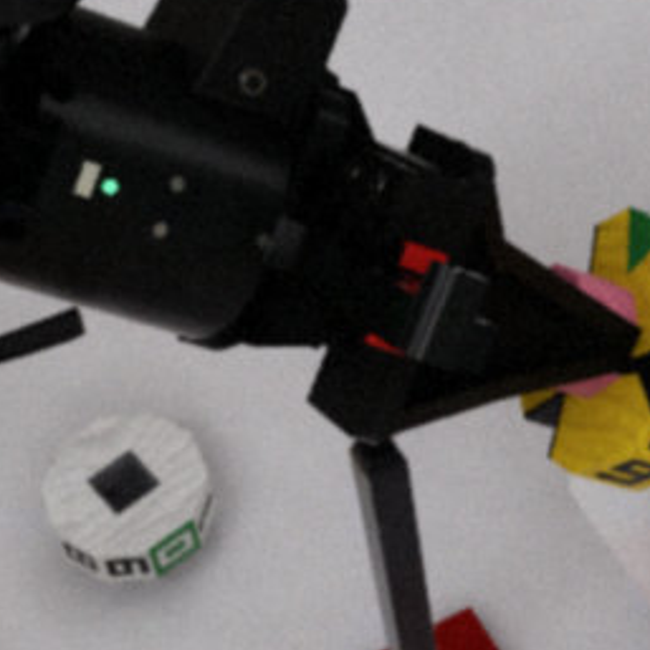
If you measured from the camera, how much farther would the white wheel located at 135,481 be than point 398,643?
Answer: around 136 millimetres
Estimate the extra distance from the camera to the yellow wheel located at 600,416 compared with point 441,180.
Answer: around 78 millimetres
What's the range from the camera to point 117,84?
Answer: around 396 millimetres
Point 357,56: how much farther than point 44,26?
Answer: around 505 millimetres
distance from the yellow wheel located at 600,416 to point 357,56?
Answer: around 459 millimetres
